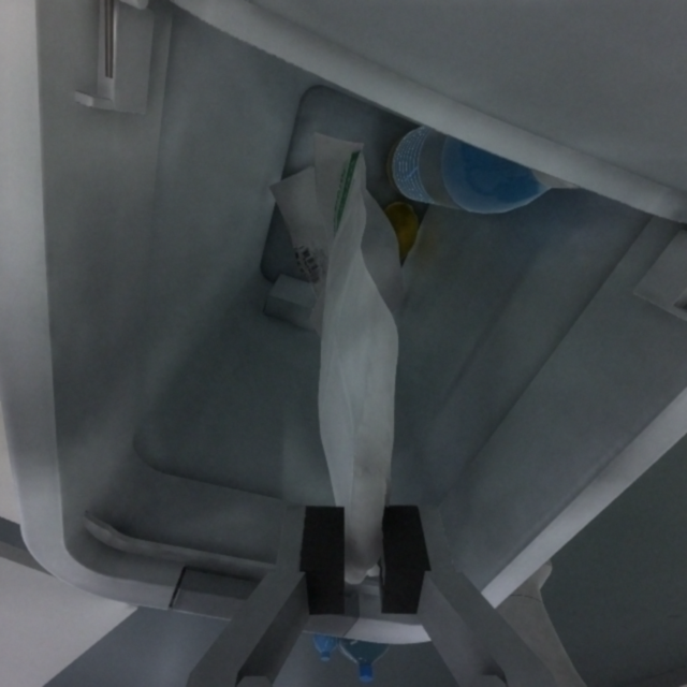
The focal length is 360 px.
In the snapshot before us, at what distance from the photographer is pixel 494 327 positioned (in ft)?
0.646

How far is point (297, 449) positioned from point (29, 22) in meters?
0.212

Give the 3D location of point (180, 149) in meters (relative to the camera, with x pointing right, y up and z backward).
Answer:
(-0.059, 0.070, -0.129)

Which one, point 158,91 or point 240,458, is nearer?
point 158,91

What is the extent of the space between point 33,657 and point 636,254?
57.65 inches

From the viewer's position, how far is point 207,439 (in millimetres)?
214

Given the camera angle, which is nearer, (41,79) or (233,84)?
(41,79)

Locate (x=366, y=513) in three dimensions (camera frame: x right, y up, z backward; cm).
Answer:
(0.5, -3.7, -7.8)

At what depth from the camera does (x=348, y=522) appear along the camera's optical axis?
82mm

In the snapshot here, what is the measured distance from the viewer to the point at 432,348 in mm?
268

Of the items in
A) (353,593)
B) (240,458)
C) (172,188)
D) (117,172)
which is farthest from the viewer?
(240,458)

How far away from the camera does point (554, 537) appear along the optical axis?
0.125m

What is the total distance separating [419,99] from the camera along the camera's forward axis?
9.0 centimetres

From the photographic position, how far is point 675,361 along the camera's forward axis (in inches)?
3.87

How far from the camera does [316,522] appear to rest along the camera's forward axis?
83 mm

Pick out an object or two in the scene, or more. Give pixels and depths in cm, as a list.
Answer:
- white plastic bag (348,451): 10.4 cm

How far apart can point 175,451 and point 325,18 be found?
0.197 meters
